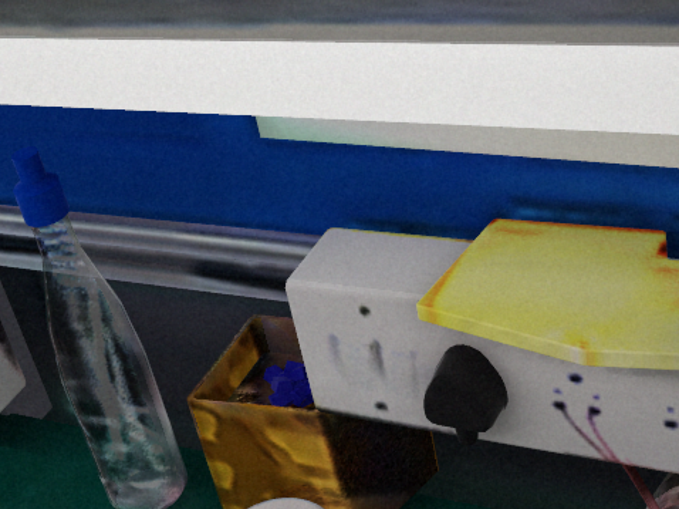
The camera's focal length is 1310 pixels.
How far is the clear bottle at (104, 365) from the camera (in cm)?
80.4
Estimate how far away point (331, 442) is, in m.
0.741
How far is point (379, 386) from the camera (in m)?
0.685
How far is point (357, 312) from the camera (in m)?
0.659
